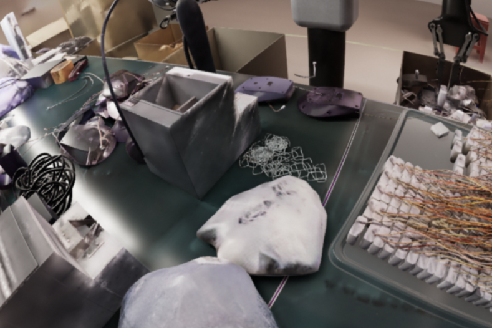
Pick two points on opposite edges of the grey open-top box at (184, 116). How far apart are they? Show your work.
True span: about 19.0 cm
Opposite edges: (148, 84), (234, 161)
Span in pixels = sqrt((234 - 148)^2 + (161 - 84)^2) = 115 px
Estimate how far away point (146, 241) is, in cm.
34.6
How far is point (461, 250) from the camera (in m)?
0.211
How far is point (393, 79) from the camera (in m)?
1.900
